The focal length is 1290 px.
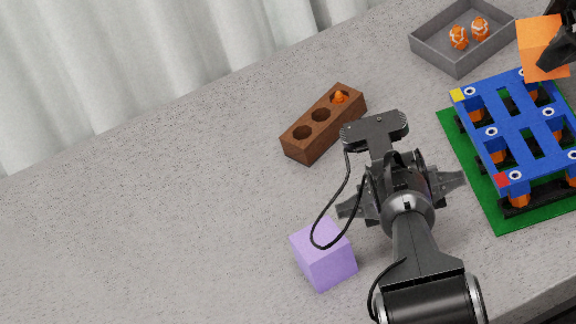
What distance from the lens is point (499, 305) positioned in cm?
154.4

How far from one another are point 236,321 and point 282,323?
0.062 meters

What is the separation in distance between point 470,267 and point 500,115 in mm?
214

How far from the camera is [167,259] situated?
172.8cm

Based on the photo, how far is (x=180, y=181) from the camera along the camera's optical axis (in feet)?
5.994

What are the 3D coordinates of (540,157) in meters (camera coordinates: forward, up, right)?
(1.688, 0.006, 0.332)

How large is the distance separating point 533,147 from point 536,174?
105 mm

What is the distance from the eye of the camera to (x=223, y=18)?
1911mm

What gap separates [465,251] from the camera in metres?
1.614

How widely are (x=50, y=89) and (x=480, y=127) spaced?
638mm

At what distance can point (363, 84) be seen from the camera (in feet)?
6.161

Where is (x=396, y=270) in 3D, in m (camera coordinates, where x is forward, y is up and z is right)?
(1.182, -0.099, 0.100)

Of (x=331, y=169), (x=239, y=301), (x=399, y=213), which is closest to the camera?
(x=399, y=213)

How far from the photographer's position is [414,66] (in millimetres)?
1878

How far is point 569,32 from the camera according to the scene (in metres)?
1.590

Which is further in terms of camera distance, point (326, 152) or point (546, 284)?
point (326, 152)

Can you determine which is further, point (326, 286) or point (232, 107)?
point (232, 107)
